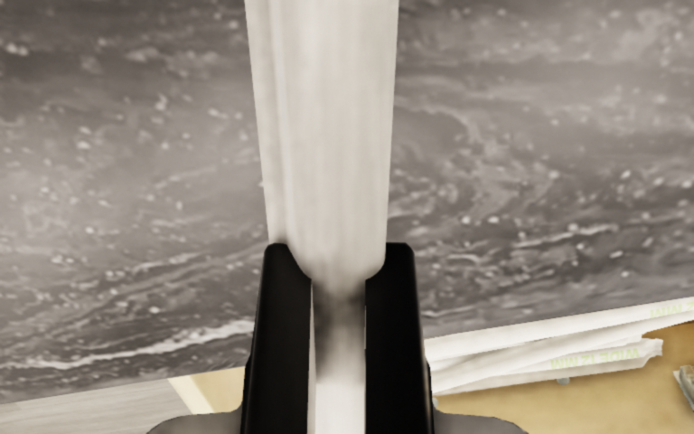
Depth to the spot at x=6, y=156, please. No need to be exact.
0.13 m.
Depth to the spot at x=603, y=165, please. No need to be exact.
0.13 m.
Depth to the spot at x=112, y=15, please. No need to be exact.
0.11 m.
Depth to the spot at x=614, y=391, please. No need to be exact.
0.37 m.
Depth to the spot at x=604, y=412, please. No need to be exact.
0.36 m.
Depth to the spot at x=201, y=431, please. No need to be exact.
0.06 m.
